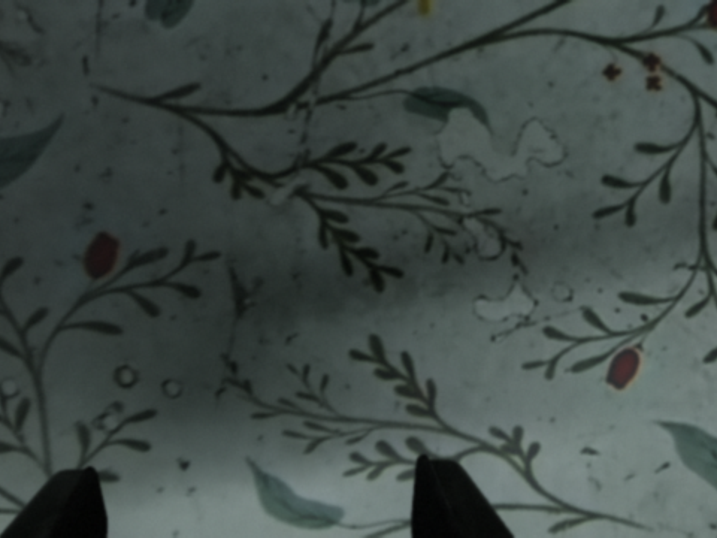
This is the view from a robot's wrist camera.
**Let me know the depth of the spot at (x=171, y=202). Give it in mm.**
154

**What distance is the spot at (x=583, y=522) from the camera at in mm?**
172

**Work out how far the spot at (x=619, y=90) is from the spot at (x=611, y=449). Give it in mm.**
90

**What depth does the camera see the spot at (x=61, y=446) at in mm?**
159

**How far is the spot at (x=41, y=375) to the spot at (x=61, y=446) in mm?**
19

